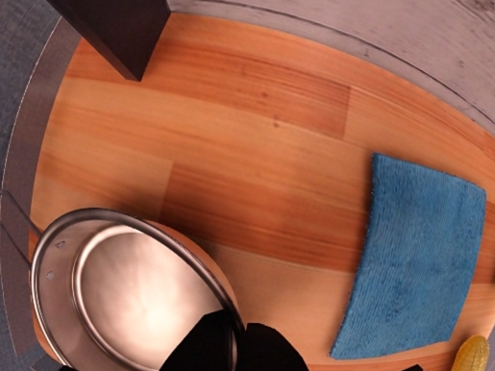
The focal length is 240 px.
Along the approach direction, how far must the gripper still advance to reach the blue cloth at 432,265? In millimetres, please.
~19 mm.
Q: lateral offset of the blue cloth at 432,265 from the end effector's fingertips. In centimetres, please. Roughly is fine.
Right: 11 cm.
